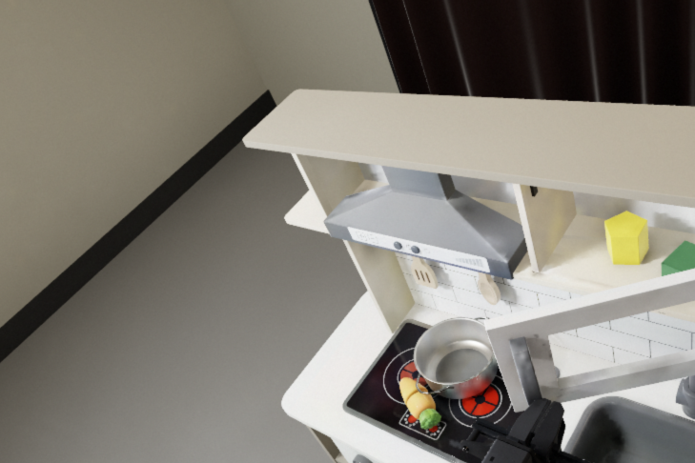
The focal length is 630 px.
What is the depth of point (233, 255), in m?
2.35
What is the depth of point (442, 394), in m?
0.90
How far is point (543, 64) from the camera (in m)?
1.43
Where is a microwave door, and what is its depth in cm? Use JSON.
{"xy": [692, 311], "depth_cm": 48.7}
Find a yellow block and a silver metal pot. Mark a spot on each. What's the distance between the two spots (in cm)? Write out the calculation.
Yellow block: pixel (628, 240), depth ~ 61.2 cm
Silver metal pot: pixel (470, 357), depth ~ 94.6 cm
Offset across the image ~ 18.7 cm
Depth offset = 94.6 - 61.2 = 33.4 cm
Distance = sqrt(offset across the image**2 + depth offset**2) = sqrt(18.7**2 + 33.4**2) = 38.3 cm
